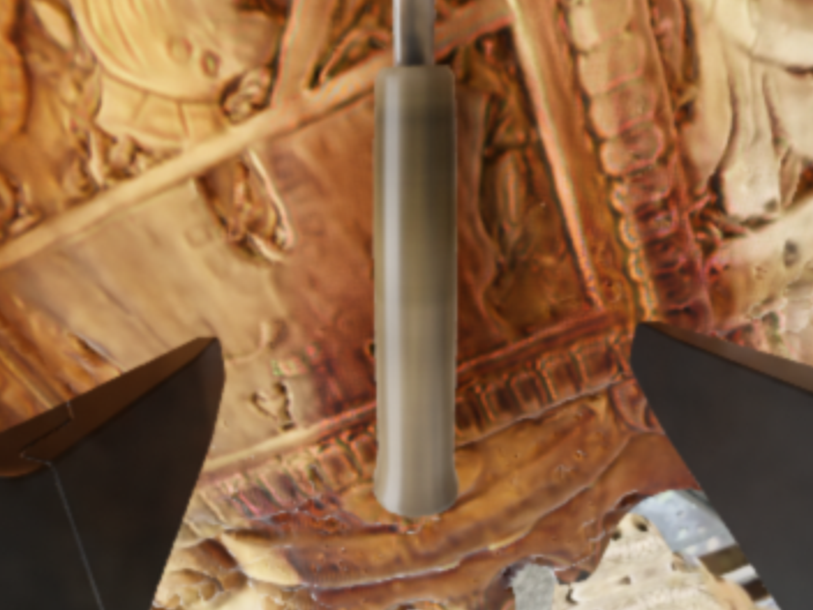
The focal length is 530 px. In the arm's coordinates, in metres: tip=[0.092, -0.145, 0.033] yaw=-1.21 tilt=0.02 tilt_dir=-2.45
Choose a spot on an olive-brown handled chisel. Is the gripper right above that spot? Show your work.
Olive-brown handled chisel: at (407, 209)
Spot straight below the gripper: (419, 319)
Offset right in the image ≈ -0.003 m
Offset up in the image ≈ 0.027 m
Image right, in the arm's axes = (cos(yaw), sin(yaw)) = (cos(-1.21), sin(-1.21)) = (0.353, -0.936)
Image up, in the arm's axes = (-sin(yaw), cos(yaw)) = (0.936, 0.353)
Move = offset right × image right + offset up × image up = -0.003 × (0.353, -0.936) + 0.027 × (0.936, 0.353) = (0.024, 0.012) m
New position = tip + move = (0.092, -0.145) + (0.024, 0.012) = (0.116, -0.133) m
Length of the move = √(0.024² + 0.012²) = 0.027 m
Lined up (within 0.02 m)? 0.027 ≥ 0.02, so no
